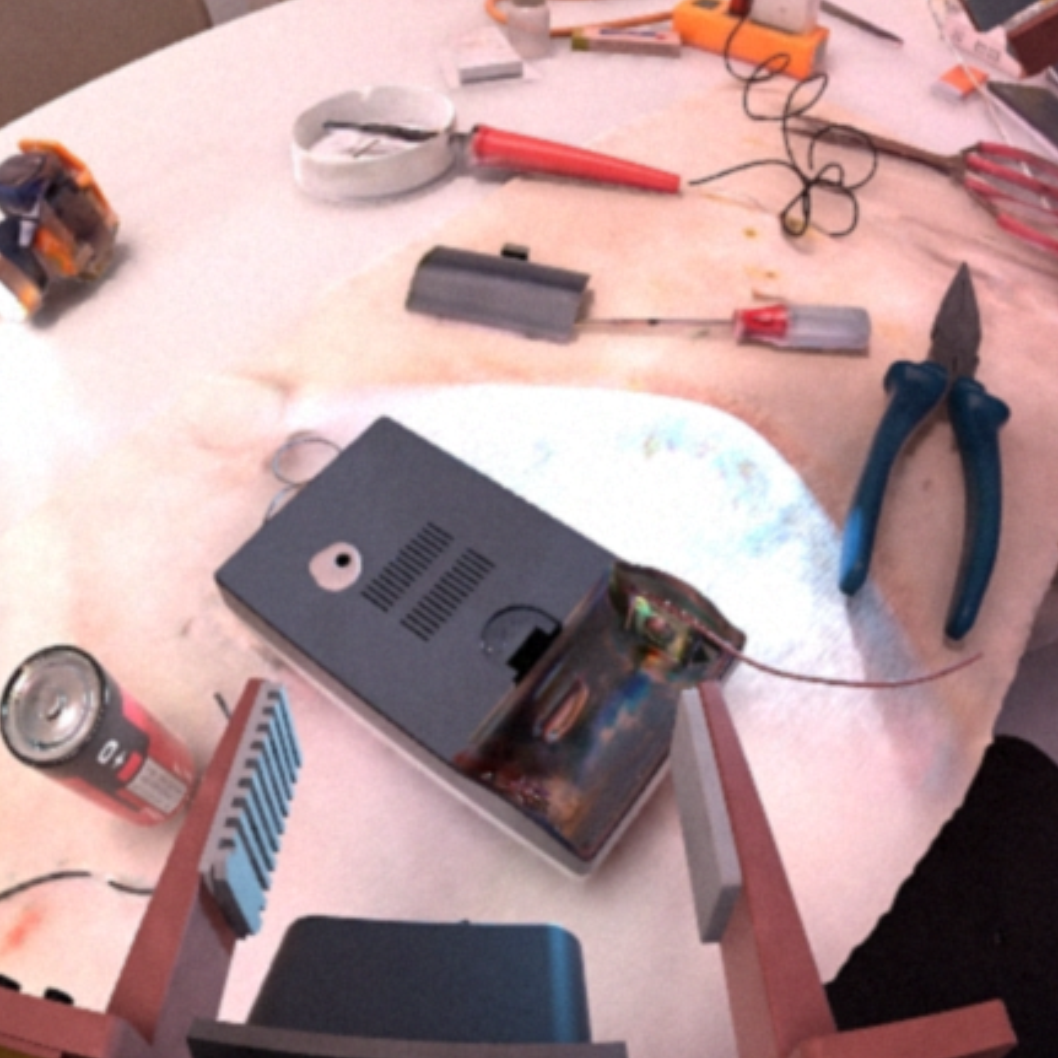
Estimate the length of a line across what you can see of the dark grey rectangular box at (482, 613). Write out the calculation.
Actual span ≈ 7.5 cm
Opposite edges: (388, 745), (554, 516)
Span in pixels = √((554 - 388)² + (745 - 516)²) = 283 px
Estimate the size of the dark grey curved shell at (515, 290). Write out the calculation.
Actual span ≈ 6.9 cm
Opposite edges: (412, 275), (581, 301)
Span in pixels = √((581 - 412)² + (301 - 275)²) = 171 px
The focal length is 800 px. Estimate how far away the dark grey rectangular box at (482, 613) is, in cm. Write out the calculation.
Depth = focal length · actual span / span in pixels = 800 · 7.5 / 283 = 21.2 cm
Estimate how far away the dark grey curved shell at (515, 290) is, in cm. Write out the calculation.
Depth = focal length · actual span / span in pixels = 800 · 6.9 / 171 = 32.3 cm
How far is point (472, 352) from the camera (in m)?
0.302
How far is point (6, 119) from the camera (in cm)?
71.1
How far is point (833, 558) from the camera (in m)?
0.249
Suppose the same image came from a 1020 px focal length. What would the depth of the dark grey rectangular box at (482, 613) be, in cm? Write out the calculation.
Depth = focal length · actual span / span in pixels = 1020 · 7.5 / 283 = 27.0 cm
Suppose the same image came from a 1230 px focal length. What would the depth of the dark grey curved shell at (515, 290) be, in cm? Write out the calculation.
Depth = focal length · actual span / span in pixels = 1230 · 6.9 / 171 = 49.6 cm
